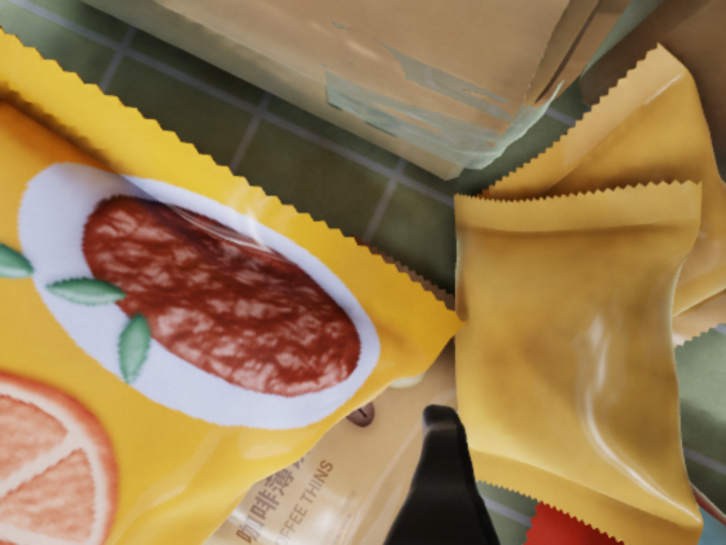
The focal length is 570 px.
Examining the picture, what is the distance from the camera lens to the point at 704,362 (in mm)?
177

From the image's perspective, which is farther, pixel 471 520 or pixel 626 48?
pixel 626 48

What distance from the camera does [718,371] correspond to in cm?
17.7

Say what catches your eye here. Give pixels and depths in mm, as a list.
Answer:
- small yellow snack packet [567, 327]: 121 mm

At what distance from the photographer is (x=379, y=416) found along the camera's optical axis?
15.8cm

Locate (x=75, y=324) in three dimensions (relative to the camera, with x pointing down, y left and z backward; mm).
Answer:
(9, 51, -100)

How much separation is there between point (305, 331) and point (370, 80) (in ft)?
0.179

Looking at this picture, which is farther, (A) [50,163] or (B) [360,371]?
(B) [360,371]

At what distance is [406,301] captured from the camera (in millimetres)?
137

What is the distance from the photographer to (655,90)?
0.134m

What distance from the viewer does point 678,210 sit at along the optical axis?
0.113m

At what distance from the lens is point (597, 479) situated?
0.404 feet

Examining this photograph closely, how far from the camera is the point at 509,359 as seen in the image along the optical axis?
13.4cm

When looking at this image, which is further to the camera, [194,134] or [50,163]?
[194,134]

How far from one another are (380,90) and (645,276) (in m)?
0.067

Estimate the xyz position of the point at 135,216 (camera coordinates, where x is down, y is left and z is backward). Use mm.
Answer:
(-11, 46, -116)

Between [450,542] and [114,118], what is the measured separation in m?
0.097

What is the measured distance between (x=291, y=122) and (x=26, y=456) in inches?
4.71
